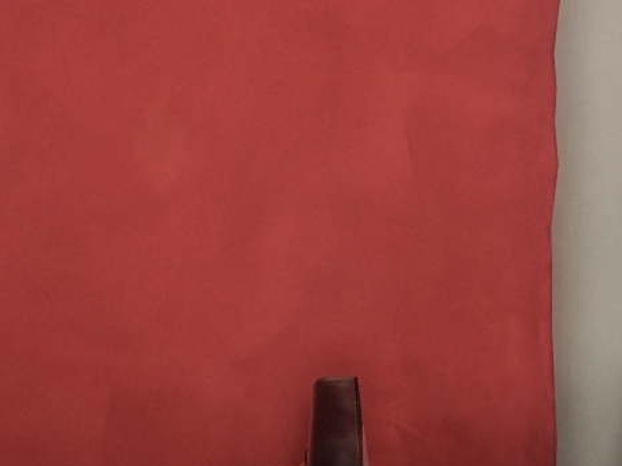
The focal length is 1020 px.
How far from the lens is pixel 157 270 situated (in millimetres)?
171

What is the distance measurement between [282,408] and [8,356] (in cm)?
4.7

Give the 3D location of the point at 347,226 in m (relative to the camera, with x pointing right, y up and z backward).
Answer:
(0.006, 0.001, -0.168)

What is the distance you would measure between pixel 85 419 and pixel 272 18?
75 mm

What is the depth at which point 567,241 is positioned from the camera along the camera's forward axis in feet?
0.566

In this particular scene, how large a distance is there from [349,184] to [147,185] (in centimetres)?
3.3

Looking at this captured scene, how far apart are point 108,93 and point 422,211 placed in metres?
0.054

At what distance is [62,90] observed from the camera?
6.43 inches

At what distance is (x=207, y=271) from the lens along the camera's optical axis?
17.1cm

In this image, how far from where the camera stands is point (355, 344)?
0.172 metres

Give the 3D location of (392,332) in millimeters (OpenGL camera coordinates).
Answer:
(14, -17, -171)

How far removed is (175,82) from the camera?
0.163m

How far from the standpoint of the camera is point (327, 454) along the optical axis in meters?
0.135

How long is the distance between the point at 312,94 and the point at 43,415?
7.2 centimetres

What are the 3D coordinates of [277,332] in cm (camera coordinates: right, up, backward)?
(-0.6, -1.7, -17.3)

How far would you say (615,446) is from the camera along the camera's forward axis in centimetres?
18.1

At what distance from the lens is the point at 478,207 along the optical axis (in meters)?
0.166

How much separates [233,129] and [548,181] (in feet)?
0.171
